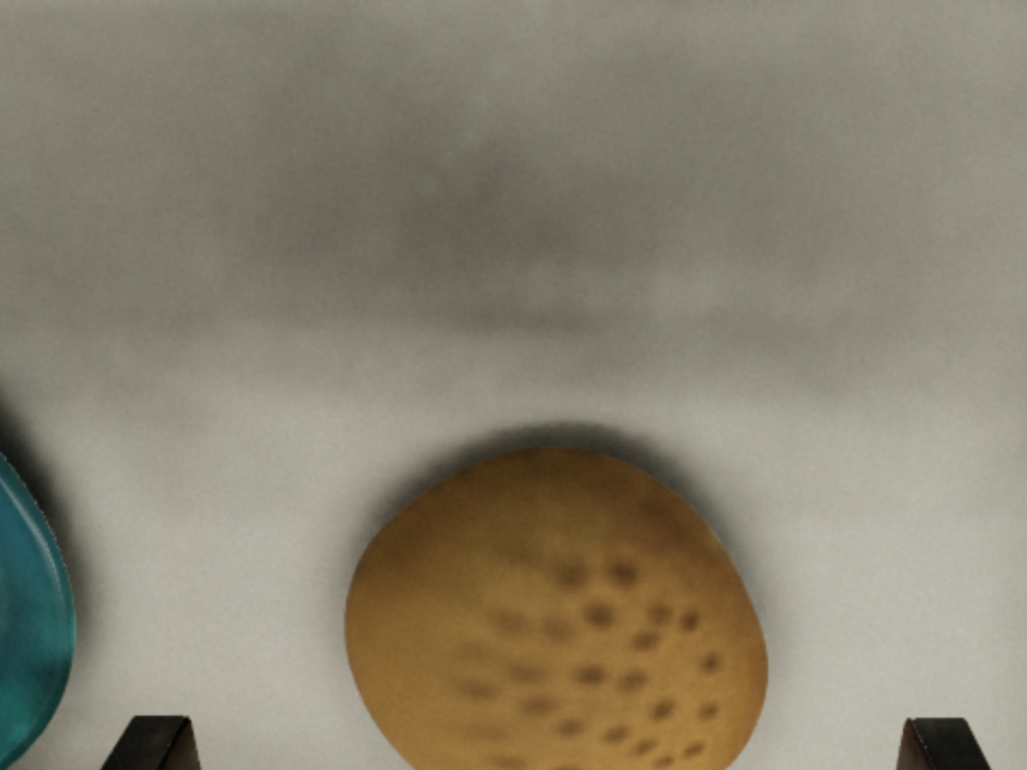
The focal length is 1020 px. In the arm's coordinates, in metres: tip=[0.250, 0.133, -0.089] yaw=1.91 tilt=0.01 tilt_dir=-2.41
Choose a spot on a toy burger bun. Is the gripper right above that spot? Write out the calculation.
Toy burger bun: at (534, 627)
Going straight down, the gripper lands at: (552, 666)
Error right in the image ≈ -0.002 m
Error up in the image ≈ 0.005 m
Image right, in the arm's axes = (cos(yaw), sin(yaw)) = (cos(1.91), sin(1.91)) = (-0.333, 0.943)
Image up, in the arm's axes = (-sin(yaw), cos(yaw)) = (-0.943, -0.333)
Move = error right × image right + error up × image up = -0.002 × (-0.333, 0.943) + 0.005 × (-0.943, -0.333) = (-0.004, -0.004) m
New position = tip + move = (0.250, 0.133) + (-0.004, -0.004) = (0.246, 0.129) m
Distance to move = √((-0.004)² + (-0.004)²) = 0.006 m
Lined up (within 0.02 m)? 0.006 < 0.02, so yes
